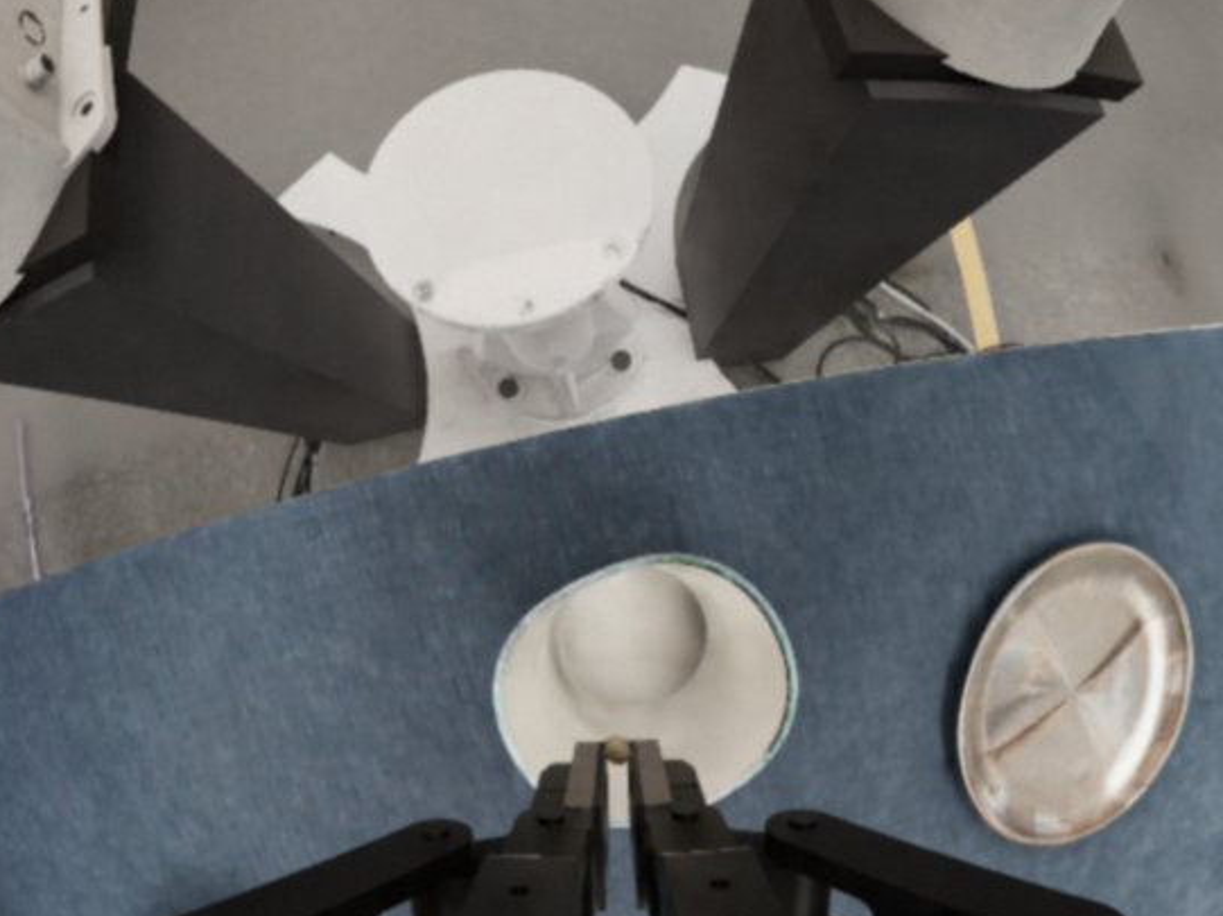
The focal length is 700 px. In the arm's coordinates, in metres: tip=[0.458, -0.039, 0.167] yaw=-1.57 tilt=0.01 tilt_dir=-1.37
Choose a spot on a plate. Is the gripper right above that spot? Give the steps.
Plate: at (1120, 679)
Where the gripper would land: (613, 672)
Offset right in the image ~ 0.235 m
Offset up in the image ~ -0.020 m
Image right, in the arm's axes = (cos(yaw), sin(yaw)) = (cos(-1.57), sin(-1.57)) = (0.001, -1.000)
Image up, in the arm's axes = (-sin(yaw), cos(yaw)) = (1.000, 0.001)
Move = offset right * image right + offset up * image up = 0.235 * (0.001, -1.000) + (-0.020) * (1.000, 0.001) = (-0.020, -0.235) m
Goal = tip + move = (0.458, -0.039) + (-0.020, -0.235) = (0.438, -0.274) m
Length of the move = sqrt((-0.020)**2 + (-0.235)**2) = 0.236 m
Lined up (within 0.02 m)? 0.236 >= 0.02, so no
